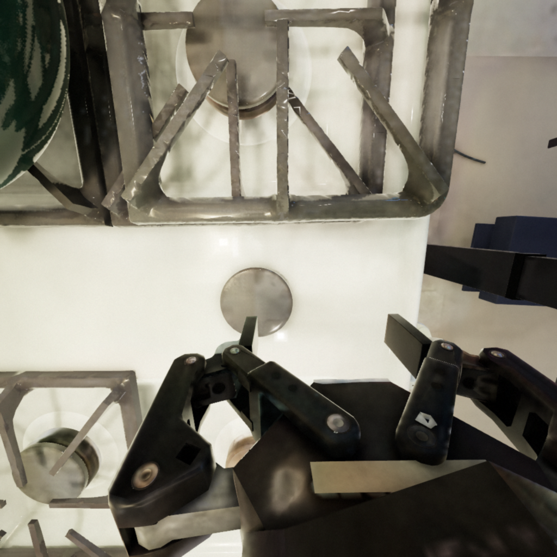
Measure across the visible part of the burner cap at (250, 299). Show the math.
Real size ≈ 6.6 cm
Edge pixels: (220, 294), (292, 308)
Size in the image = √((292 − 220)² + (308 − 294)²) = 73 px
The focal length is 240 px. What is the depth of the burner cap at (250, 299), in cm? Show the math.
Distance = focal length × real size / size in the image = 240 × 6.6 / 73 = 21.7 cm
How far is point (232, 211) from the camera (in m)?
0.17
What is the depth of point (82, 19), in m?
0.17
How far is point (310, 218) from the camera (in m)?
0.17
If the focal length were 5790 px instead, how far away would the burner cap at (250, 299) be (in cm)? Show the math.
Distance = focal length × real size / size in the image = 5790 × 6.6 / 73 = 523.5 cm
